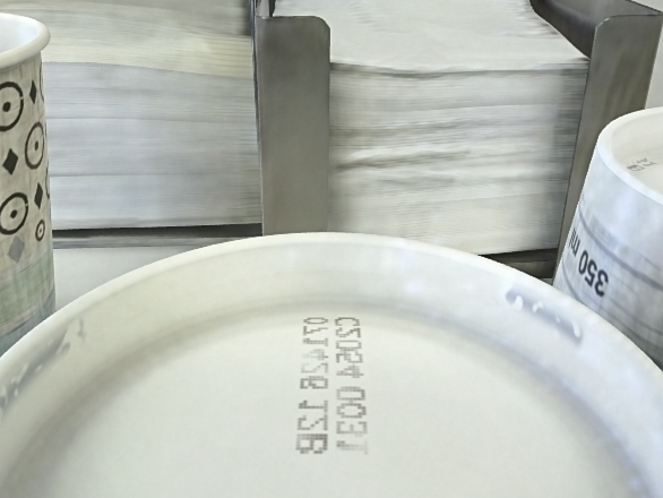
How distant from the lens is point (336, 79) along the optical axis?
24.9 centimetres

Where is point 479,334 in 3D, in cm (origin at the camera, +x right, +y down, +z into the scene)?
(1.7, 1.0, 7.9)

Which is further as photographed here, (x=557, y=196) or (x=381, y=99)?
(x=557, y=196)

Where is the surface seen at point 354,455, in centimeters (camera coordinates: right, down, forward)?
(0.2, 1.9, 6.3)

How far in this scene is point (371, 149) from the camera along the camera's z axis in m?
0.261

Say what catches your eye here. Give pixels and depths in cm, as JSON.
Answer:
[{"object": "napkin holder", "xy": [303, 209], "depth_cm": 25.4}]

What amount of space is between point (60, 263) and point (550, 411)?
270 millimetres

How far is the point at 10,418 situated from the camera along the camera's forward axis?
6.1cm

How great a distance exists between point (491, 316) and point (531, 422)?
1.4 centimetres

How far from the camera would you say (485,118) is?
10.18 inches

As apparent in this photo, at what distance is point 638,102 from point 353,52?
105 millimetres

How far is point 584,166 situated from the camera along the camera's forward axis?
0.831ft

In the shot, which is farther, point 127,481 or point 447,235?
point 447,235

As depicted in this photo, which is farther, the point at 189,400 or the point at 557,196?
the point at 557,196

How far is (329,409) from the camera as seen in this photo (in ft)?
0.225

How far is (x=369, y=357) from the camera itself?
7.5cm

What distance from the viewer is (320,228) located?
258 mm
